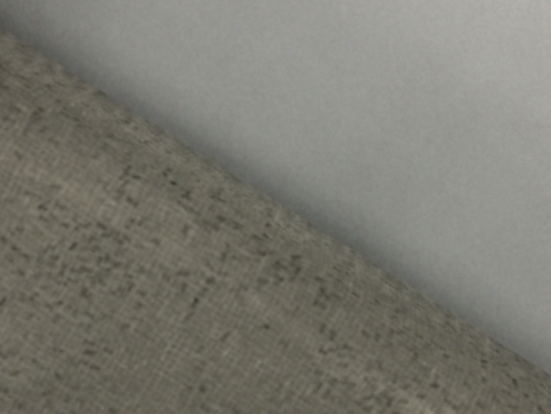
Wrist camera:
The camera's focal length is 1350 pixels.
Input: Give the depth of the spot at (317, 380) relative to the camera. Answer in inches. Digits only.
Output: 7.9
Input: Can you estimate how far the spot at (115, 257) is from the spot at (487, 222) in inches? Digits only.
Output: 3.0
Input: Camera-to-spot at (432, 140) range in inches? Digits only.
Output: 9.5
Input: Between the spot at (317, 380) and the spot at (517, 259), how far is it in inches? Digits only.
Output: 2.4
